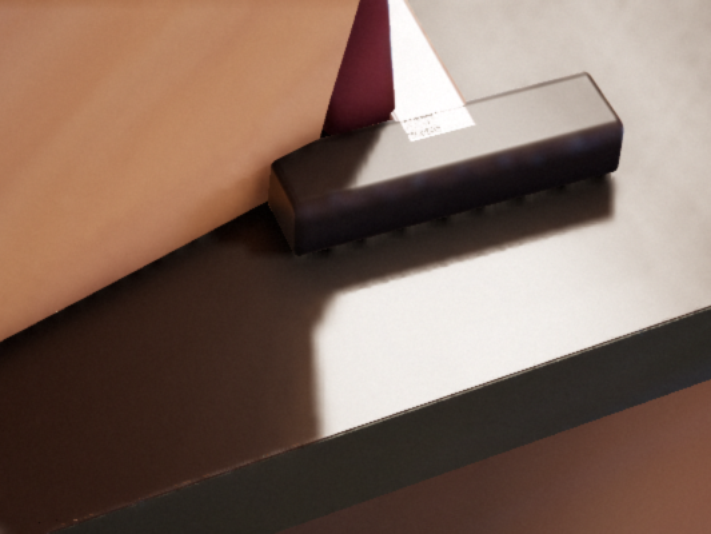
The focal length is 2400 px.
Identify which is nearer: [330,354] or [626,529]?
[330,354]

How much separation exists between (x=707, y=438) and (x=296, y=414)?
0.316 ft

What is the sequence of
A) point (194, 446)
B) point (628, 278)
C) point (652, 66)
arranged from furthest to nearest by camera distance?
point (652, 66) → point (628, 278) → point (194, 446)

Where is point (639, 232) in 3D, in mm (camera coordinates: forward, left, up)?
(409, -48, 6)

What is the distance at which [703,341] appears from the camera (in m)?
0.405

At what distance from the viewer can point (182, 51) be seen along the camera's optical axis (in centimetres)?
35.9

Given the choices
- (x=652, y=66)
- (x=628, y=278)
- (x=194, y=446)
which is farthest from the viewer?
(x=652, y=66)

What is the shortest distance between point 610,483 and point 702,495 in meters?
0.026

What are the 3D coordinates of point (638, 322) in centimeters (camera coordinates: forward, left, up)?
(39.5, -4.7, -0.9)

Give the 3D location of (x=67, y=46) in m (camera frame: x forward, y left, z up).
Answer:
(0.343, 0.041, 0.032)

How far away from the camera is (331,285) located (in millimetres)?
398

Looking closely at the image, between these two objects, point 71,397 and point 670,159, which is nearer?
point 71,397

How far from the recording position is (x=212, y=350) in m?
0.388

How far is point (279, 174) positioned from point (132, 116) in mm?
40

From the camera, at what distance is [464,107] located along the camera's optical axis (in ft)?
1.345

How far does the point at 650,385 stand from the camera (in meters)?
0.407

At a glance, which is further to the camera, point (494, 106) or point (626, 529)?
point (626, 529)

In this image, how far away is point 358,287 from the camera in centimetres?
39.8

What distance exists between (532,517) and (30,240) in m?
0.114

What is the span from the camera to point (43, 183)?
0.363 meters

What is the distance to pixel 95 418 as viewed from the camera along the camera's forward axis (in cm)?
37.7

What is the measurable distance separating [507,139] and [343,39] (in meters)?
0.038

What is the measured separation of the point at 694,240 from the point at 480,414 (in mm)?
50
